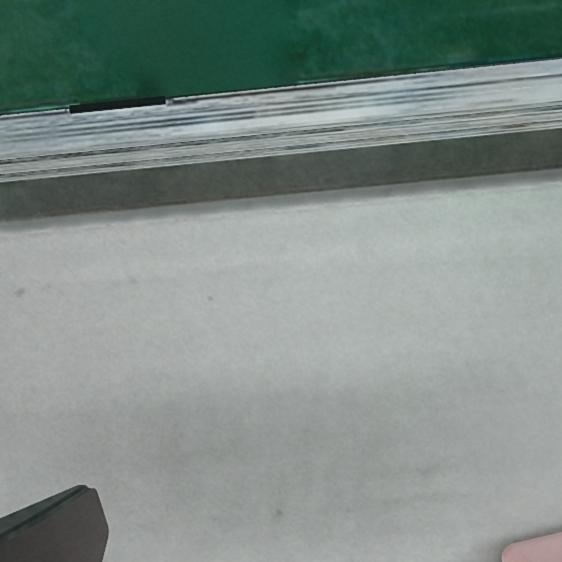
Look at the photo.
**My fingers vs point (176,426): how far apart, left to right? (Unit: inches) A rough figure will do. Return JSON. Count right as positive.**
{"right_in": -4}

**If the gripper were to line up with point (135,79), would it shift left or right? Return JSON.**
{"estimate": "left"}

**Still short of point (176,426) after the jaws advance 24 inches straight ahead? Return JSON.**
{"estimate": false}

**Checking alignment with point (245,232): does the arm go left or right? Return JSON.**
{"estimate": "left"}

